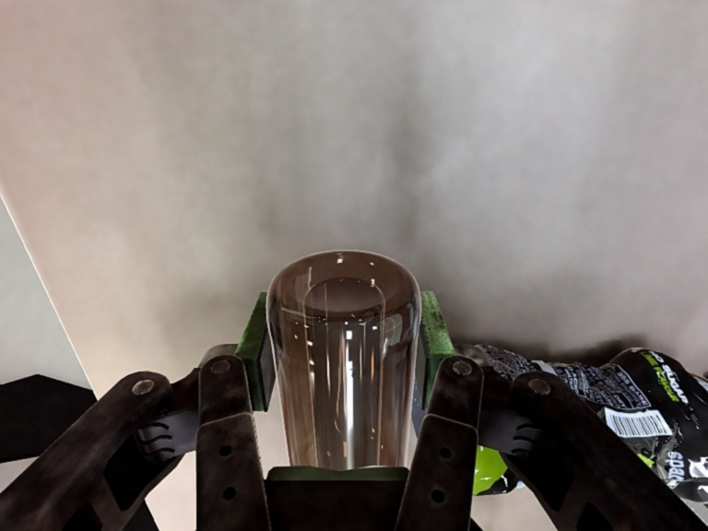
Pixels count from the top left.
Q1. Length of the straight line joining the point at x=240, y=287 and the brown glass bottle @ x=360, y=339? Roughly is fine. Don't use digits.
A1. nine centimetres

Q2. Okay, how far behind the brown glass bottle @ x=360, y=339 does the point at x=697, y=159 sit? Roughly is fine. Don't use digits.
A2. four centimetres

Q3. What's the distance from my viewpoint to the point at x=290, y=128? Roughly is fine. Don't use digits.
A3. fourteen centimetres

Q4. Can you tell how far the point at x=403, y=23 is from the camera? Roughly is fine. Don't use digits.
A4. thirteen centimetres

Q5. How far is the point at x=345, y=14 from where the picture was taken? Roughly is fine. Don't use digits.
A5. twelve centimetres

